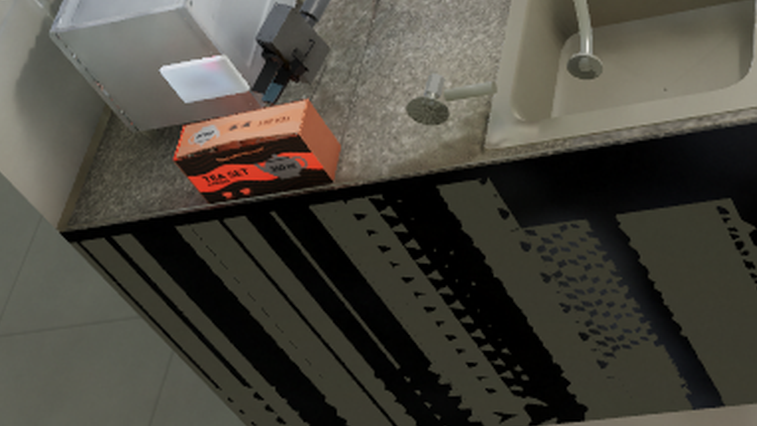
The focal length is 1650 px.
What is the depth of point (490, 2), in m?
3.213
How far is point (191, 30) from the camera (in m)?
3.026
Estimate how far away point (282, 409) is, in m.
3.617
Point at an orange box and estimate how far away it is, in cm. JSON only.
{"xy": [252, 177], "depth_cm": 302.6}
